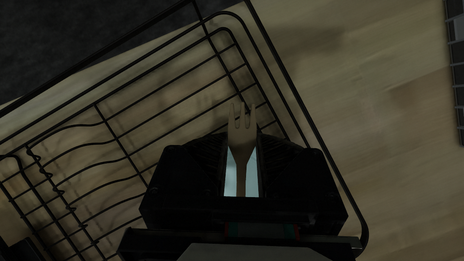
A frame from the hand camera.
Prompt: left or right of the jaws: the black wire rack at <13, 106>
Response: Left

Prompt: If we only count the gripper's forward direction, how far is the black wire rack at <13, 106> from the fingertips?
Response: Around 10 millimeters

